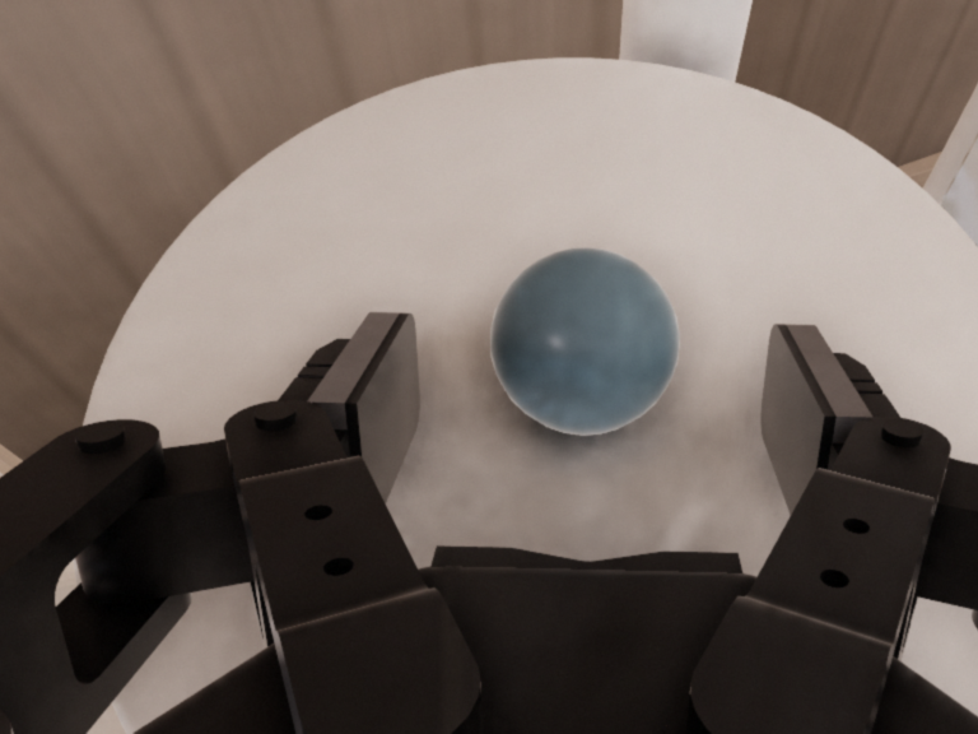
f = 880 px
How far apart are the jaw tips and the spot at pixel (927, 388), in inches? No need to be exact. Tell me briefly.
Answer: Roughly 3 inches.
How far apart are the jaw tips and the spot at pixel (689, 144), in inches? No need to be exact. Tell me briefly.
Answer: Roughly 3 inches.
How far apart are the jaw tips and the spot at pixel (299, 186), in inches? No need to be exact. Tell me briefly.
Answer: Roughly 3 inches.
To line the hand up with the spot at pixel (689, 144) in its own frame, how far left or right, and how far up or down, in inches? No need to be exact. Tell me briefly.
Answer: You'd move 1 inch right and 1 inch up.
